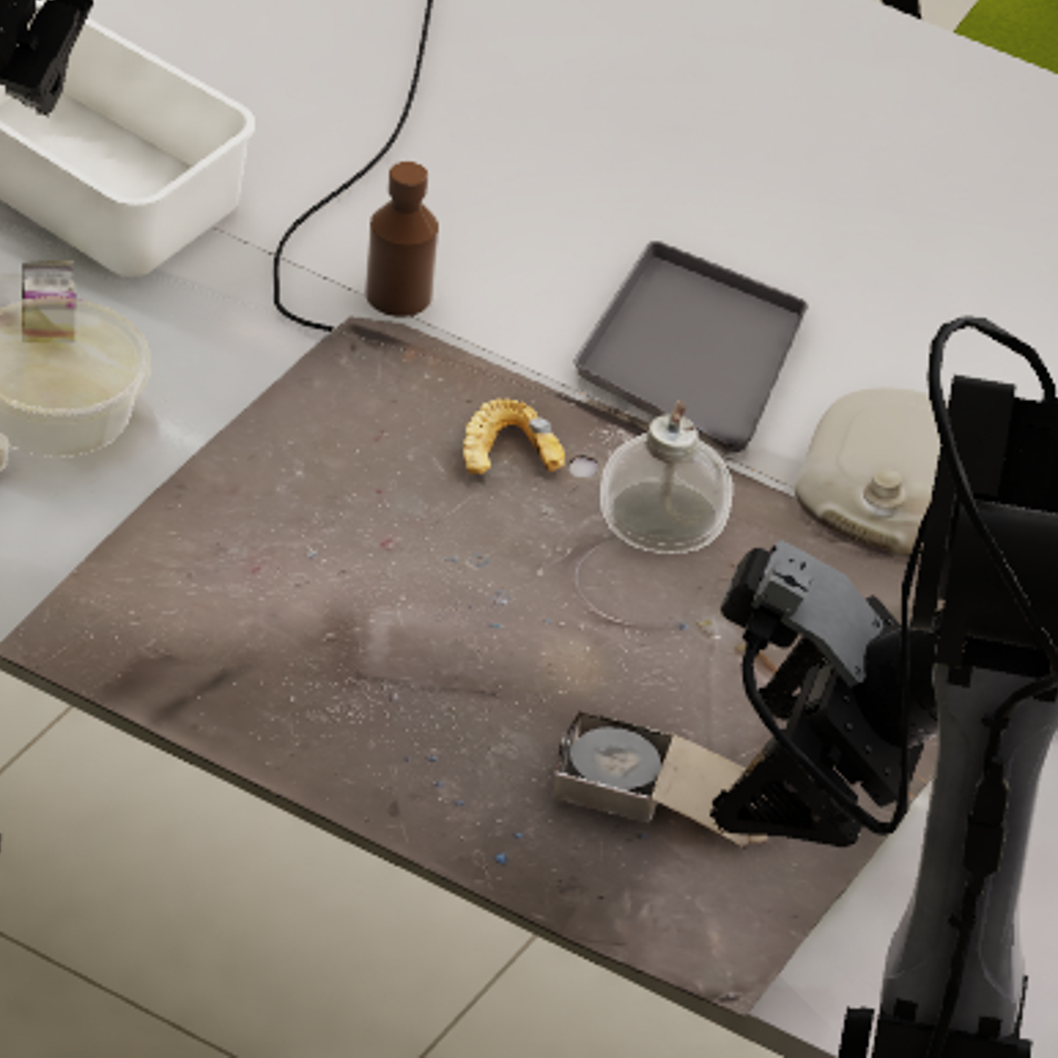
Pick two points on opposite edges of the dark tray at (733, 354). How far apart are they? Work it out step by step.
Physical span ~ 11.0 cm
Edges: (614, 297), (775, 383)
Span in the image = sqrt((775 - 614)**2 + (383 - 297)**2) = 183 px
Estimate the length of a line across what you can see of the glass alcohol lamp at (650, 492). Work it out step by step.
Physical span ~ 7.3 cm
Edges: (600, 485), (731, 504)
Span in the image = sqrt((731 - 600)**2 + (504 - 485)**2) = 132 px
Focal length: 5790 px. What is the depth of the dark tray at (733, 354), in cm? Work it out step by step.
Depth = focal length * physical span / span in the image = 5790 * 11.0 / 183 = 348.0 cm
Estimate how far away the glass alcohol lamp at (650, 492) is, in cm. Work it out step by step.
Depth = focal length * physical span / span in the image = 5790 * 7.3 / 132 = 320.2 cm
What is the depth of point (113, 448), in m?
3.299
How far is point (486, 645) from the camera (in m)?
3.168
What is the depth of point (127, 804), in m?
4.173
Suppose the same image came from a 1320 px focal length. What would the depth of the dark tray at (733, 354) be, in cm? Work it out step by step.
Depth = focal length * physical span / span in the image = 1320 * 11.0 / 183 = 79.3 cm
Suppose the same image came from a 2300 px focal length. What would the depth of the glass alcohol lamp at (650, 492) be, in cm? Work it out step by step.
Depth = focal length * physical span / span in the image = 2300 * 7.3 / 132 = 127.2 cm
